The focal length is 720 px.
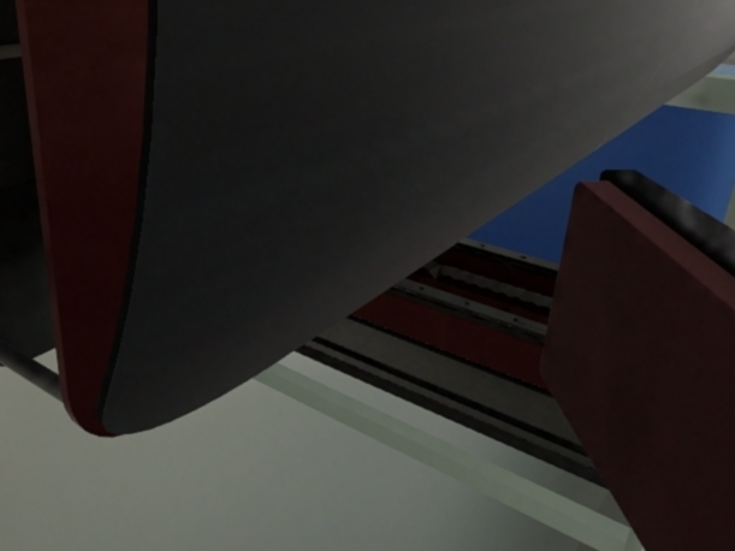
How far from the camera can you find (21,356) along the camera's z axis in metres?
0.670

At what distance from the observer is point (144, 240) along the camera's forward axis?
0.062m

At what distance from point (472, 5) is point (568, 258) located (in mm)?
39

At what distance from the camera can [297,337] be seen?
4.77 inches

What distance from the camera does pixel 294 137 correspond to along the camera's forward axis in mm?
75

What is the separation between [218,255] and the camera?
2.95 inches

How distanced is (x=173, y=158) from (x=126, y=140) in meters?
0.532

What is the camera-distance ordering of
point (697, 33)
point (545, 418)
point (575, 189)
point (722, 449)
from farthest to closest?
point (545, 418), point (697, 33), point (575, 189), point (722, 449)

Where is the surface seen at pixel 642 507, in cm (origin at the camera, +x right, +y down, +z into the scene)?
(2.2, 1.9, 6.3)

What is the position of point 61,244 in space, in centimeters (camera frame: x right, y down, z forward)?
(-23.4, -2.3, 52.7)

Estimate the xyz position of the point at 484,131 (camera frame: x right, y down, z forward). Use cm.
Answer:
(2.0, -2.5, 12.6)

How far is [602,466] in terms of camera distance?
70mm

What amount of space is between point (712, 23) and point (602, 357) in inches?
9.75

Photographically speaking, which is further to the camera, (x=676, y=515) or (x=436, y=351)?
(x=436, y=351)

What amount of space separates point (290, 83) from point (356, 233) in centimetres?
3.9

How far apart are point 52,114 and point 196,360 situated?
46.4 cm

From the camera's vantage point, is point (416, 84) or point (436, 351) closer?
point (416, 84)

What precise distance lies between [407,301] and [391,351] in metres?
0.082

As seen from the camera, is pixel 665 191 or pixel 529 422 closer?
pixel 665 191

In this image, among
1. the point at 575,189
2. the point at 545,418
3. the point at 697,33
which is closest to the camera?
the point at 575,189

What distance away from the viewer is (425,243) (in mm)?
146

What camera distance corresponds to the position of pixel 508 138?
0.142 m

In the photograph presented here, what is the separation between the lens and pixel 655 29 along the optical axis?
0.197m
